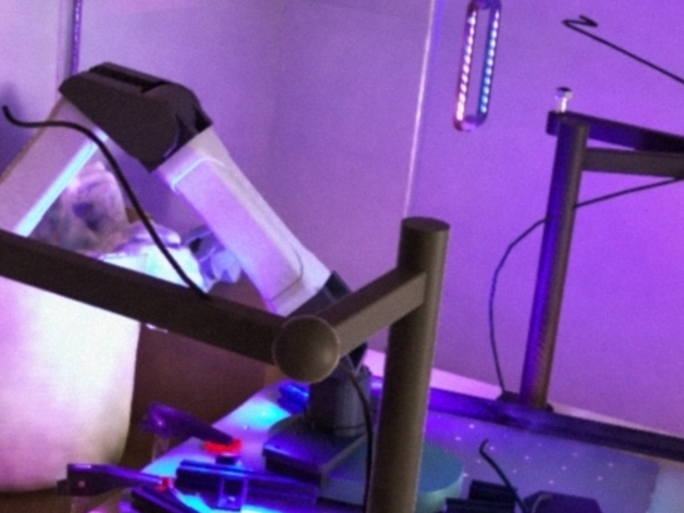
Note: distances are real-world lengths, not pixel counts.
The direct distance between the spot at pixel (423, 77) and the spot at pixel (228, 187) works out to 3 feet.
The distance from the camera to the spot at pixel (81, 421) comes out to 6 feet.
Measured from the camera, the spot at pixel (228, 187) is 4 feet away.
Comparing how far the spot at pixel (423, 77) and the spot at pixel (224, 182) are from the camera, the nearer is the spot at pixel (224, 182).
